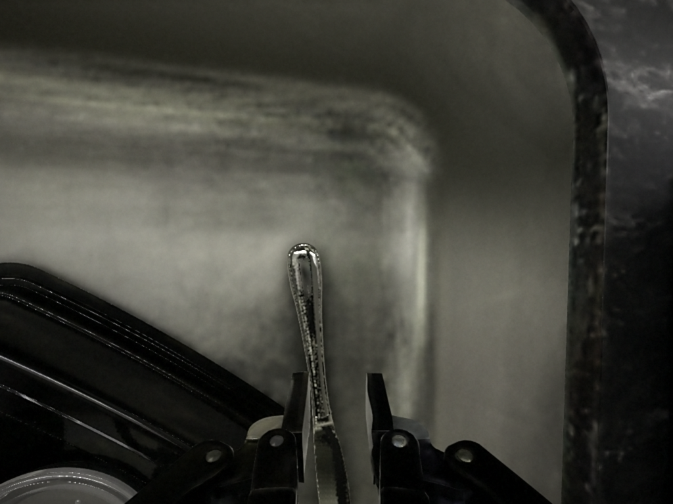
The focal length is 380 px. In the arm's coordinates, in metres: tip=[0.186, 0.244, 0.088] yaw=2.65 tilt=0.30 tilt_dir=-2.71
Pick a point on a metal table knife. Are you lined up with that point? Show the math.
Metal table knife: pixel (305, 266)
Where the gripper would land: (316, 350)
Error right in the picture ≈ -0.006 m
Error up in the picture ≈ 0.052 m
Picture right, in the arm's axes = (cos(yaw), sin(yaw)) = (cos(2.65), sin(2.65)) = (-0.882, 0.472)
Picture up, in the arm's axes = (-sin(yaw), cos(yaw)) = (-0.472, -0.882)
Move = error right · picture right + error up · picture up = -0.006 · (-0.882, 0.472) + 0.052 · (-0.472, -0.882) = (-0.019, -0.049) m
New position = tip + move = (0.186, 0.244) + (-0.019, -0.049) = (0.167, 0.195) m
Length of the move = √((-0.019)² + (-0.049)²) = 0.053 m
Lined up (within 0.02 m)? 0.053 ≥ 0.02, so no
